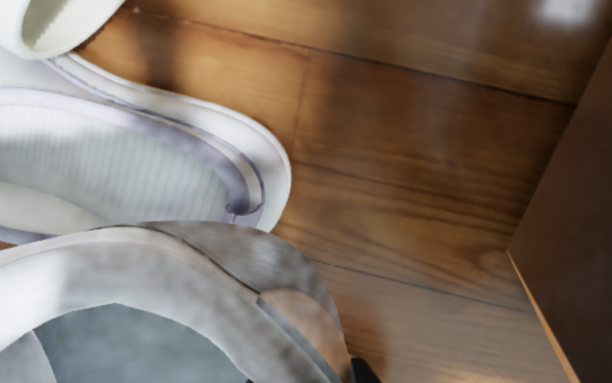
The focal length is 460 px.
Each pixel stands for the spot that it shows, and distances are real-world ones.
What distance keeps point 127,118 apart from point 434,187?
0.177m

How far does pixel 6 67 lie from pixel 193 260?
188 millimetres

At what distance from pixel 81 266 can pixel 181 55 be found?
8.54 inches

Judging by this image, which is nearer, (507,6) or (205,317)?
(205,317)

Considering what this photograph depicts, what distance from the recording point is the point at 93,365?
13.4 cm

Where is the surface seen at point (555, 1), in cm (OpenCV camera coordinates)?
(12.8, -9.7, 24.4)

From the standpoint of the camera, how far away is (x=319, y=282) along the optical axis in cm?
12.3

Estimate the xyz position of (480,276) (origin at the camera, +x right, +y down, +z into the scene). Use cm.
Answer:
(11.5, 5.6, 30.1)

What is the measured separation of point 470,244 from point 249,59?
0.584ft

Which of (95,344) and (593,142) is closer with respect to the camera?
(95,344)

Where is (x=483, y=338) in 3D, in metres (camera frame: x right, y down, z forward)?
(0.124, 0.103, 0.317)

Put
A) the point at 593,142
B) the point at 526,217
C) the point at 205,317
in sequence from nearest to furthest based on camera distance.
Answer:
1. the point at 205,317
2. the point at 593,142
3. the point at 526,217

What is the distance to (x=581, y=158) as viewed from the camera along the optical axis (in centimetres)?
20.6

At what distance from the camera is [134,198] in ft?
0.866

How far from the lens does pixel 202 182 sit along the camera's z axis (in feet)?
0.847

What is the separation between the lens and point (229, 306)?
84 mm

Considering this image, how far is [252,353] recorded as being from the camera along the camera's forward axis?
0.079 meters

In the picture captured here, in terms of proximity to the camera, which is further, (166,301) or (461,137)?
(461,137)

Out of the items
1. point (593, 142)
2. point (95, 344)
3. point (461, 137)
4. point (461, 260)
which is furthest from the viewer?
point (461, 260)

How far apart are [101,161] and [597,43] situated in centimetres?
27.4

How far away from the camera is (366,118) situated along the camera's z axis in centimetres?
27.7

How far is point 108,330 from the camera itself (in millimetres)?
134
